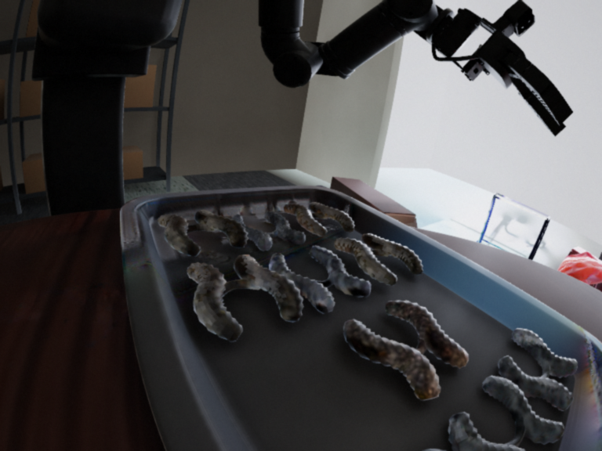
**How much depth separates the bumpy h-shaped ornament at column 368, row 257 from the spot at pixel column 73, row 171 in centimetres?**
roughly 18.6 cm

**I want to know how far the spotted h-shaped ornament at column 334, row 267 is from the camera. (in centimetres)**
roughly 16.2 cm

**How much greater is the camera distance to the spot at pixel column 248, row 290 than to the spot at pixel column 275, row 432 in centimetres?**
roughly 6.8 cm

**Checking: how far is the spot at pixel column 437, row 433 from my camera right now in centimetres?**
roughly 7.3 cm

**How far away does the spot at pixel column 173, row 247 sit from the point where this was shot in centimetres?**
roughly 15.1 cm

